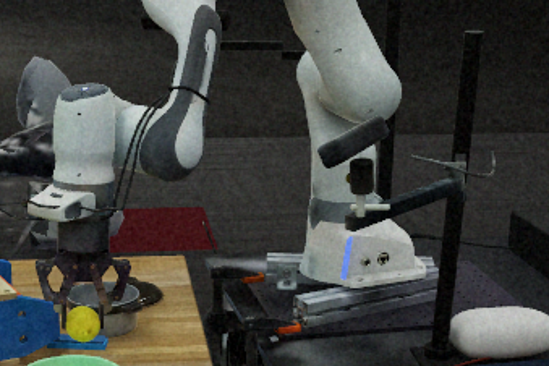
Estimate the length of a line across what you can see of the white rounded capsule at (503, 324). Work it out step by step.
Real span ≈ 8.1 cm
Edge pixels: (503, 307), (505, 357)
Span in pixels = √((505 - 503)² + (357 - 307)²) = 50 px
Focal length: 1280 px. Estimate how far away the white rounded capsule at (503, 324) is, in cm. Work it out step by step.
Distance from the camera = focal length × real span / span in pixels = 1280 × 8.1 / 50 = 207.4 cm
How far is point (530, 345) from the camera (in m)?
2.045
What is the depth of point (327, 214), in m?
2.190
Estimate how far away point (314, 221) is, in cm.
221.2
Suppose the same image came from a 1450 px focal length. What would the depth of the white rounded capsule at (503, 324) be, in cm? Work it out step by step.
Distance from the camera = focal length × real span / span in pixels = 1450 × 8.1 / 50 = 234.9 cm
